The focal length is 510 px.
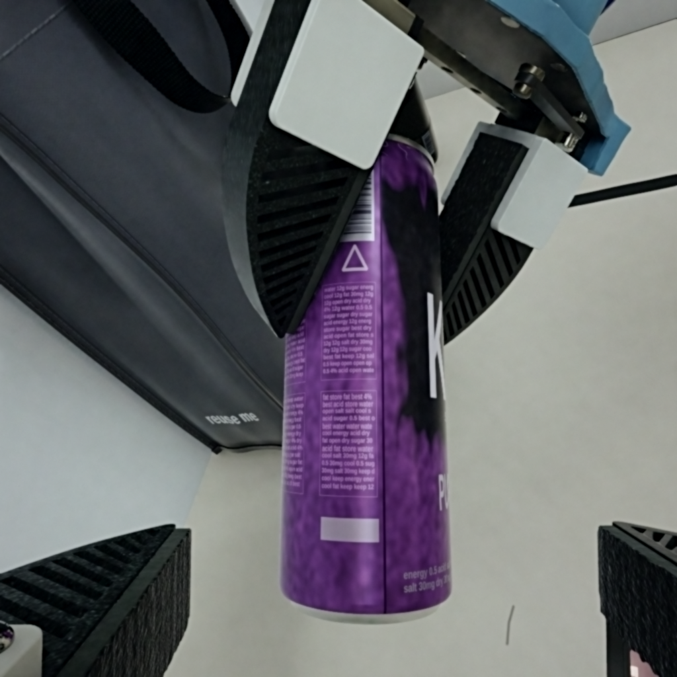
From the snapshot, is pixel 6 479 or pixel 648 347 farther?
pixel 648 347

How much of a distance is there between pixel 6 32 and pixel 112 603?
0.925 feet

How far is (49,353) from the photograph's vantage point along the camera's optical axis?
410 millimetres

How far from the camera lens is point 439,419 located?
163 millimetres

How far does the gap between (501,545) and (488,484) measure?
0.047m

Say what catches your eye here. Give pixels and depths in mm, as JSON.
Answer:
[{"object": "beverage can", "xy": [379, 535], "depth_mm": 145}]

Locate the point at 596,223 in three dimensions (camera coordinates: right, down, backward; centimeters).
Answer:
(25.8, -11.5, -51.2)

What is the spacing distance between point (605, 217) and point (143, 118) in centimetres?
43.6

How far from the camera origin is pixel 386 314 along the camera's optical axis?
159 millimetres

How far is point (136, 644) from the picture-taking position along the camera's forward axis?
0.268 feet

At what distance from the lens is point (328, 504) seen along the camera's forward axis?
14.9cm

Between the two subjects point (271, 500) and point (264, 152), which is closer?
point (264, 152)

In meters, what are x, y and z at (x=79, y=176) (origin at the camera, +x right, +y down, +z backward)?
(-0.143, -0.089, -0.283)

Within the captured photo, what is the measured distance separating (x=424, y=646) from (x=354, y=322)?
303 mm

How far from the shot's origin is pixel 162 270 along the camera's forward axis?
0.331 meters

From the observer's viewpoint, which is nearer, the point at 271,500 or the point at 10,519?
the point at 10,519

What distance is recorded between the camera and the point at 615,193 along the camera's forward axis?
52.4 centimetres

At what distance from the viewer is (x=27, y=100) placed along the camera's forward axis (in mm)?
256
